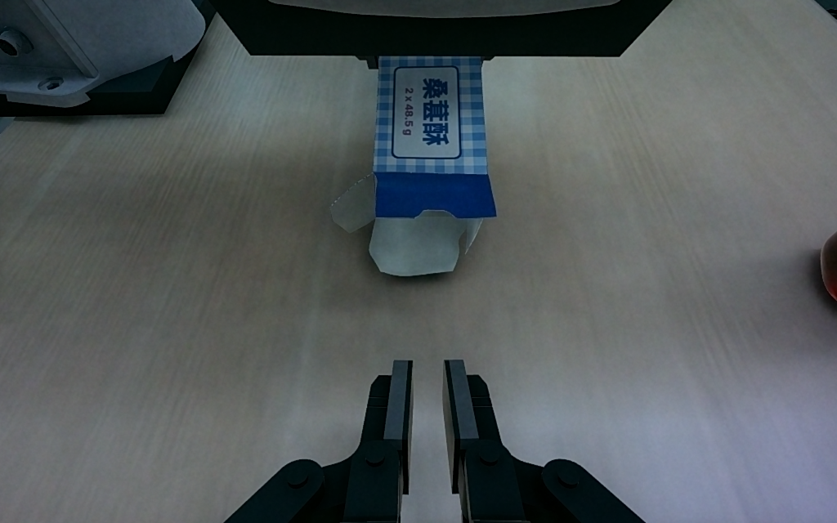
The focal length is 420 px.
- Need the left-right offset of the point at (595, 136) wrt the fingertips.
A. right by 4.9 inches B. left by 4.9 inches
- A
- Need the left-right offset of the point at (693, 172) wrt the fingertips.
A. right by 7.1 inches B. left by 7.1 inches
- A
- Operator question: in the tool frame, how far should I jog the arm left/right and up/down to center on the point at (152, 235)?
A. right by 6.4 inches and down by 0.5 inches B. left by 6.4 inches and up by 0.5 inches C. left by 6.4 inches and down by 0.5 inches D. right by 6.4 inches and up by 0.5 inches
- B
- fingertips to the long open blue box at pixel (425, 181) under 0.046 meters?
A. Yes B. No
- B
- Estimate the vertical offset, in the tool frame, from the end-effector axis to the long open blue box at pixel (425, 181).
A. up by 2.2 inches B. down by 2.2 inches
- A
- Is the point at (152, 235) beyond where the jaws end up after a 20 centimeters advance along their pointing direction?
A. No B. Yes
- A
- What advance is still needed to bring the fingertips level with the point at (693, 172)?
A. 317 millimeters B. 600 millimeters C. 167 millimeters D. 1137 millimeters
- C
